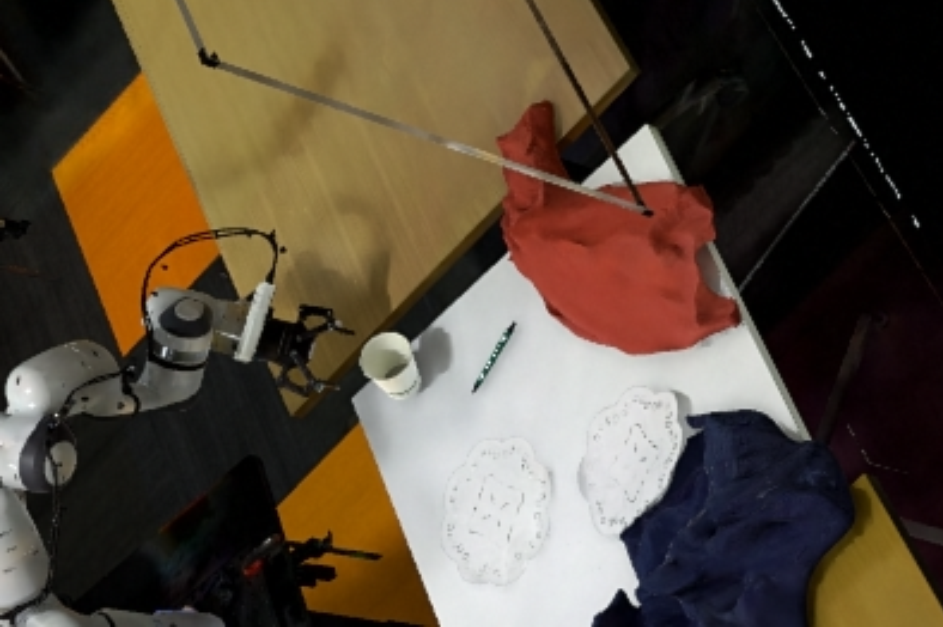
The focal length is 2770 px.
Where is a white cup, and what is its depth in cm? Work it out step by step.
Pixel: (381, 352)
Edge pixels: (369, 339), (418, 388)
Size in pixels = √((418 − 369)² + (388 − 339)²) = 69 px
Physical size ≈ 12.1 cm
Distance = focal length × physical size ÷ size in pixels = 2770 × 12.1 ÷ 69 = 485.8 cm
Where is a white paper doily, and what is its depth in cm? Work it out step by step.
Pixel: (611, 489)
Edge pixels: (611, 535), (646, 388)
Size in pixels = √((646 − 611)² + (535 − 388)²) = 151 px
Physical size ≈ 23.8 cm
Distance = focal length × physical size ÷ size in pixels = 2770 × 23.8 ÷ 151 = 436.6 cm
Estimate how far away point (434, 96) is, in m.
4.880
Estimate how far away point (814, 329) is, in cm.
514.5
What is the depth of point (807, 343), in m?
5.146
